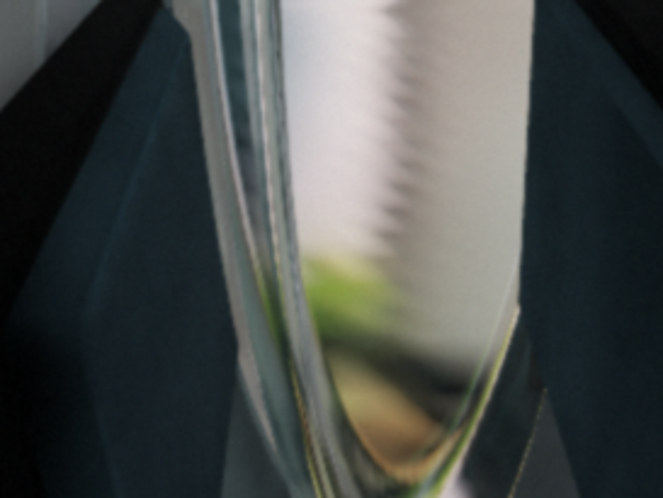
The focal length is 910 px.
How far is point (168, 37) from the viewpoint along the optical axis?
0.059 metres

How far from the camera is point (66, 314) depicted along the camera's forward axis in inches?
1.32

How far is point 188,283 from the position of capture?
54 mm

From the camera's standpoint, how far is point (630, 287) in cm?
4.7

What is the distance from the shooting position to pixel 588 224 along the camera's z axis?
0.054 metres
